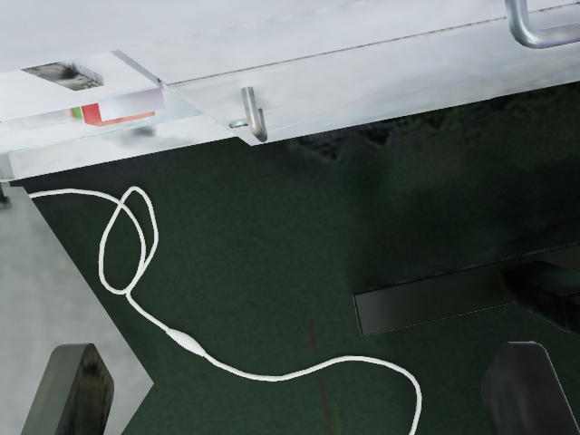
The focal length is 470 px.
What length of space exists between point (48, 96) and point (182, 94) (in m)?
0.079

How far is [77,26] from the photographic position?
0.277 feet

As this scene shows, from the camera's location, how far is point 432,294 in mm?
845

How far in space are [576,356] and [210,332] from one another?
29.25 inches

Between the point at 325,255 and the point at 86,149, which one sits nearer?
the point at 86,149

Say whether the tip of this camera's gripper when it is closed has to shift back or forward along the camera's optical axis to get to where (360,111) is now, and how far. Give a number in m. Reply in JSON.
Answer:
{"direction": "forward", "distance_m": 0.473}

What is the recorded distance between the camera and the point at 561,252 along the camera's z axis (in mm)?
839

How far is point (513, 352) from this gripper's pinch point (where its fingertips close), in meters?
0.047

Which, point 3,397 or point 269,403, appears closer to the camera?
point 3,397

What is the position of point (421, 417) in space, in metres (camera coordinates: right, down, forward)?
(0.271, 0.410, 0.960)

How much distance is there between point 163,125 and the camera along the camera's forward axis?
79.2 centimetres

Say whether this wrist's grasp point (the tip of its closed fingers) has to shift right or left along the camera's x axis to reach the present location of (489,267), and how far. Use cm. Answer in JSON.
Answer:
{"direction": "right", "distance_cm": 35.7}

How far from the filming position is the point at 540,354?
9.2 centimetres

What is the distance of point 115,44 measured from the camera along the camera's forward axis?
0.098m

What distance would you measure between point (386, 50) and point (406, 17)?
0.058 metres

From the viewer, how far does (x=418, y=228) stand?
36.35 inches

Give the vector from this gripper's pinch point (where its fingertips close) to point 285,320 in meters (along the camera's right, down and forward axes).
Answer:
(-0.010, 0.183, 0.827)

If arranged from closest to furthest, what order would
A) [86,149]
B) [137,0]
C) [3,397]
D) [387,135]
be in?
[137,0] < [3,397] < [86,149] < [387,135]

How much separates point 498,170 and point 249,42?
2.703 ft

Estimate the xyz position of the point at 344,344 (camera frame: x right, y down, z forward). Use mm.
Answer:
(111, 257, 945)

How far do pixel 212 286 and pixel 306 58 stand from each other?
2.402ft

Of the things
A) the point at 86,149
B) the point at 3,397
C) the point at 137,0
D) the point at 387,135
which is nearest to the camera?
the point at 137,0

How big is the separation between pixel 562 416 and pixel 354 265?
0.852 metres

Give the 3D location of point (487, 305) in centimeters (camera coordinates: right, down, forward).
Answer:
(35.7, 16.0, 84.7)

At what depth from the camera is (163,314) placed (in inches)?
36.97

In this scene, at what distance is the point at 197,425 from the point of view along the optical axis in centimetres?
96.1

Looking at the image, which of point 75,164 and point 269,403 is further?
point 269,403
